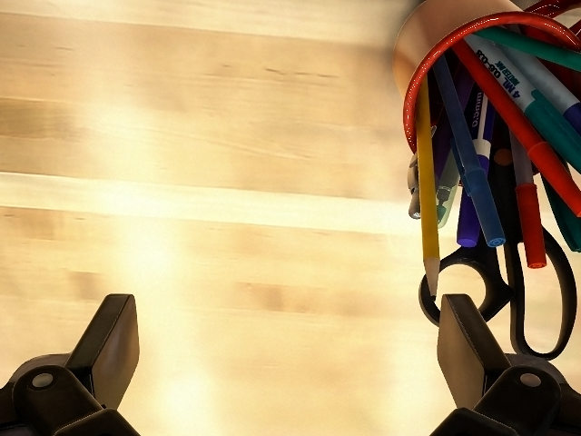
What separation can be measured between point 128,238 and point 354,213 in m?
0.160

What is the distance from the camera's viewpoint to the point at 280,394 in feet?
1.716

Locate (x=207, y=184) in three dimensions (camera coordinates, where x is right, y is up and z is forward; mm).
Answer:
(-56, 22, 415)

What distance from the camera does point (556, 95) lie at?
0.977 feet

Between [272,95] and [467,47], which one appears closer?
[467,47]

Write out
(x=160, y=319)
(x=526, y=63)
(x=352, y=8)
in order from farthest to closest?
(x=160, y=319) → (x=352, y=8) → (x=526, y=63)

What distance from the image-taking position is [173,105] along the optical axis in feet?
1.262

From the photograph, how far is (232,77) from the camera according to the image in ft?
1.231

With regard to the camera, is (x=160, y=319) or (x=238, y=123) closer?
(x=238, y=123)

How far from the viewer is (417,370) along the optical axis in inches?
20.03

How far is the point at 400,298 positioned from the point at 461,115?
0.645ft

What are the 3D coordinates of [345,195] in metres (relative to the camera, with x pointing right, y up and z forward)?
(0.037, 0.015, 0.420)

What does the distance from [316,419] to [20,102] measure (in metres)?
0.349

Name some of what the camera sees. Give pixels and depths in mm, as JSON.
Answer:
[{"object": "yellow pencil", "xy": [427, 221], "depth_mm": 273}, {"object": "red pen", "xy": [489, 82], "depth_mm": 314}, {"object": "green pen", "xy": [556, 54], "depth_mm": 284}]

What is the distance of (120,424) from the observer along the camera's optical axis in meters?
0.107

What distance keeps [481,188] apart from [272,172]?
0.534 feet

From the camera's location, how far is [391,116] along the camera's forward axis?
38.9cm

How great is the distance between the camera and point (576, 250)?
28.5 centimetres
